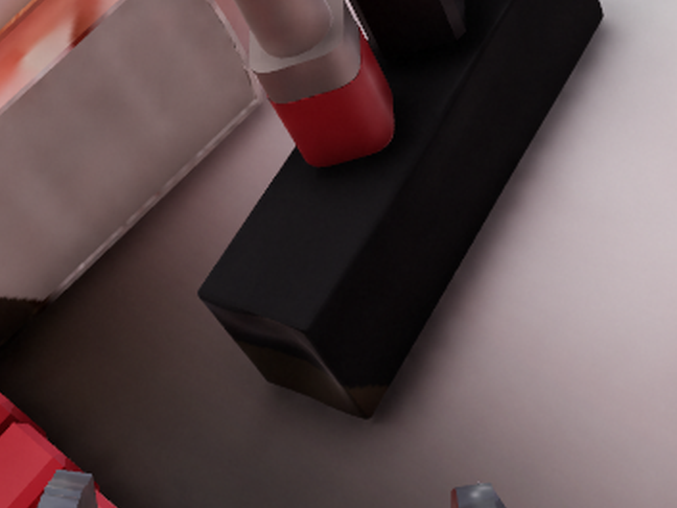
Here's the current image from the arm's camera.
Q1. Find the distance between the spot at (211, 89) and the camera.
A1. Roughly 324 millimeters

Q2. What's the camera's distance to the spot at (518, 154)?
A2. Roughly 286 millimeters

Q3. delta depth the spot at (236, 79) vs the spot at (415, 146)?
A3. Roughly 75 millimeters

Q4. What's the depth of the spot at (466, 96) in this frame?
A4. Roughly 262 millimeters

